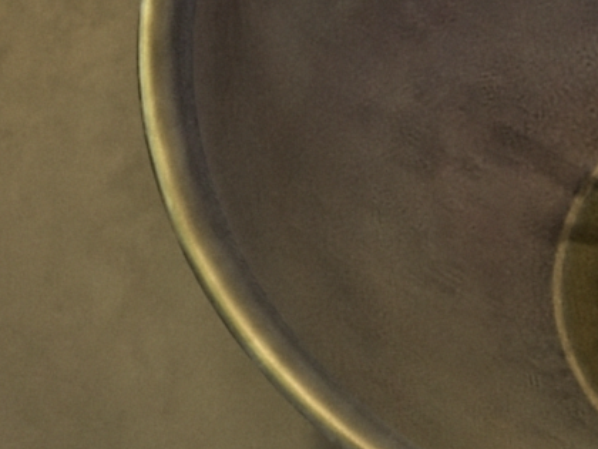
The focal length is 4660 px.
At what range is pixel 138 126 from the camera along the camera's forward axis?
77.2 cm

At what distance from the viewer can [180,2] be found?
69.1 centimetres

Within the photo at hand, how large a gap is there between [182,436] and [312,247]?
0.134 feet

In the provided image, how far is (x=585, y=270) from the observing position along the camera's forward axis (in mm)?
747

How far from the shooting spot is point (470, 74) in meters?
0.755

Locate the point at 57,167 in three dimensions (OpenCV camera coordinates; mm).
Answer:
(-40, -9, 769)

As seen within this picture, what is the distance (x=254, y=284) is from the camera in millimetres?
663

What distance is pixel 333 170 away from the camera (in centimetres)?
73.2

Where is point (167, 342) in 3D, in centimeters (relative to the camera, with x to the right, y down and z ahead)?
(-2.1, 1.9, 74.8)

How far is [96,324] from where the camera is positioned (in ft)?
2.465

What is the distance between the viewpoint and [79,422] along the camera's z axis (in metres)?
0.741

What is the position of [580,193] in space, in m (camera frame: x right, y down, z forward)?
(0.046, -0.005, 0.756)

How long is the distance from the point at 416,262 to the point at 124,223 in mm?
54

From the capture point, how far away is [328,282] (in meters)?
0.718
